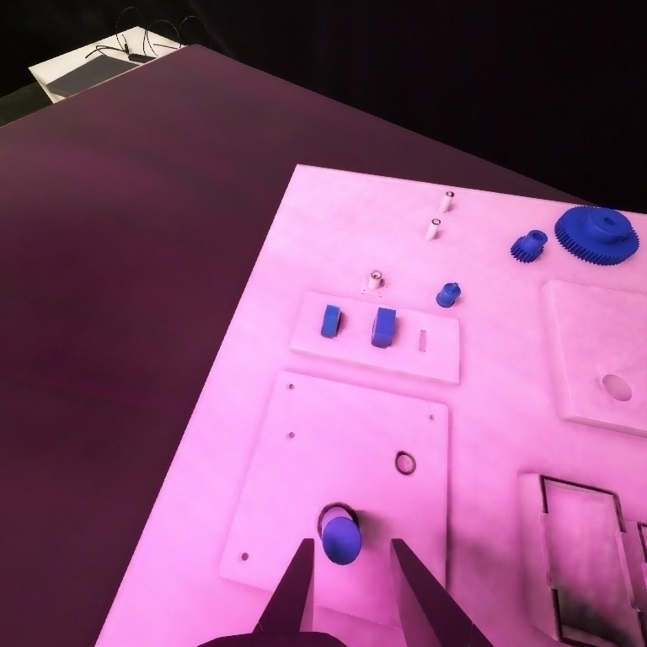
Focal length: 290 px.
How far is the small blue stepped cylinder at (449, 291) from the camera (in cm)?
23.0
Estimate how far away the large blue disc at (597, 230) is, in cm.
25.8
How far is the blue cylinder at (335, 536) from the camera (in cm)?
11.6
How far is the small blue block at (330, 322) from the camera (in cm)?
19.9
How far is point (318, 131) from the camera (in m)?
0.35
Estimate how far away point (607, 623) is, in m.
0.14
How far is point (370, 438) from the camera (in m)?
0.17
